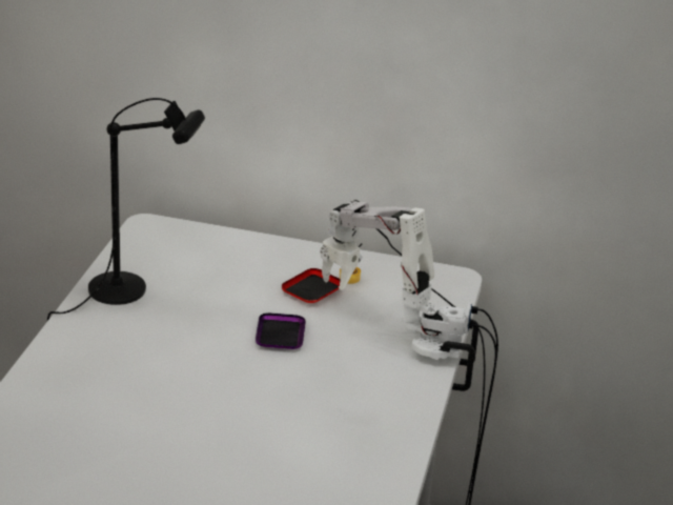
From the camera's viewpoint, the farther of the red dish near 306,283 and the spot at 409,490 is the red dish near 306,283.
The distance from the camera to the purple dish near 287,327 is 2.66 metres.
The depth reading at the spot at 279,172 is 2.95 metres.
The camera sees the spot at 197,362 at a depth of 2.55 metres.
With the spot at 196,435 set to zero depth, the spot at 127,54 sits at 0.53 metres.
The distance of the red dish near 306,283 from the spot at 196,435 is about 0.52 metres.
